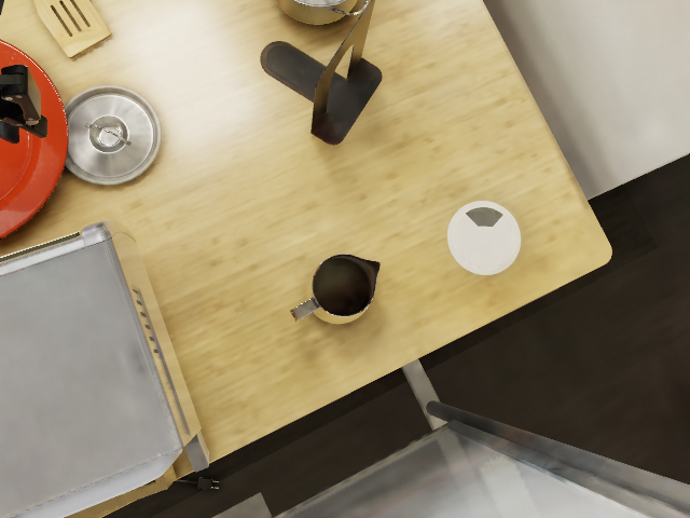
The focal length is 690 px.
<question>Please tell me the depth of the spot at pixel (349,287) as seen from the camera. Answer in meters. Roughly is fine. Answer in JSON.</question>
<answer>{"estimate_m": 0.82}</answer>
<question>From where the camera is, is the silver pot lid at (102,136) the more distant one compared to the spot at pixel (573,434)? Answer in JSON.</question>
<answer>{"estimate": false}</answer>
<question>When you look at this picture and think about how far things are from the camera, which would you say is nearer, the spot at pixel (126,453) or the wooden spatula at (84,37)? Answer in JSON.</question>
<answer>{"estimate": "spot at pixel (126,453)"}</answer>
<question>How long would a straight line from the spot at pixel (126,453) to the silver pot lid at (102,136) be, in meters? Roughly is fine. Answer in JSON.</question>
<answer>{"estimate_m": 0.42}</answer>
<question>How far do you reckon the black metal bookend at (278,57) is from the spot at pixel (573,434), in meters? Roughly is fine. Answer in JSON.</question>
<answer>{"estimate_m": 1.24}</answer>
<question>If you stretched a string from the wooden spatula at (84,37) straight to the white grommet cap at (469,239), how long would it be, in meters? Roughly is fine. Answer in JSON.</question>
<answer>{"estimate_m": 0.52}</answer>
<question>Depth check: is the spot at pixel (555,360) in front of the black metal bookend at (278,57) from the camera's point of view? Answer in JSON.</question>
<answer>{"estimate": false}</answer>
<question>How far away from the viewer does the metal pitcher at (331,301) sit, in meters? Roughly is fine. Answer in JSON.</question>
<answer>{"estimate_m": 0.81}</answer>
